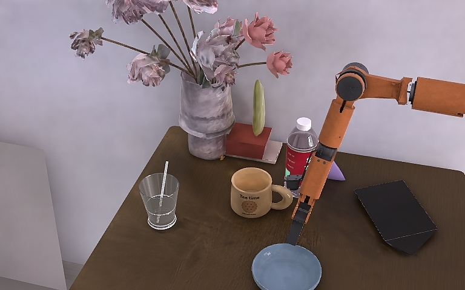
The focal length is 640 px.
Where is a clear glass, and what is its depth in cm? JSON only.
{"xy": [166, 215], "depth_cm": 136.7}
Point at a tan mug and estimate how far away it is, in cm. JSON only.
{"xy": [255, 186], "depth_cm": 147.2}
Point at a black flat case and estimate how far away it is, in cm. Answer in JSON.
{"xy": [399, 212], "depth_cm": 140.9}
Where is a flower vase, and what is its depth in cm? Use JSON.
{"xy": [204, 112], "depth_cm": 149.2}
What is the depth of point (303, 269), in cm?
129.0
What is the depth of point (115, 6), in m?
1.286
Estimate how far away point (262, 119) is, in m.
1.535
